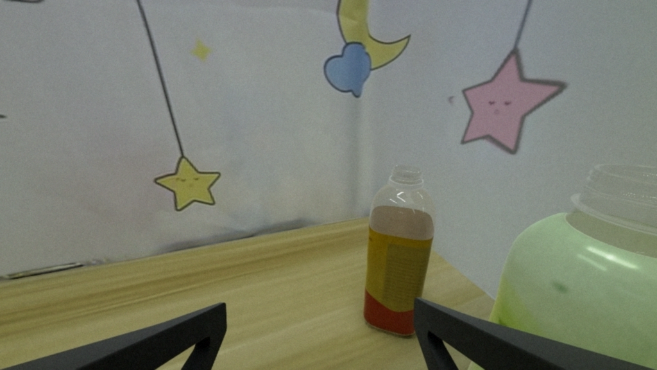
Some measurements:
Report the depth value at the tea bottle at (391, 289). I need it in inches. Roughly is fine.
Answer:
Somewhere near 8 in.
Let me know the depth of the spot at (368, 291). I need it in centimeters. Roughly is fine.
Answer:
Its depth is about 22 cm.
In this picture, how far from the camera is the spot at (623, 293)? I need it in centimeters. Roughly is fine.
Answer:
Somewhere near 8 cm.
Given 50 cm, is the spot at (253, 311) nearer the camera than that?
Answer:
yes
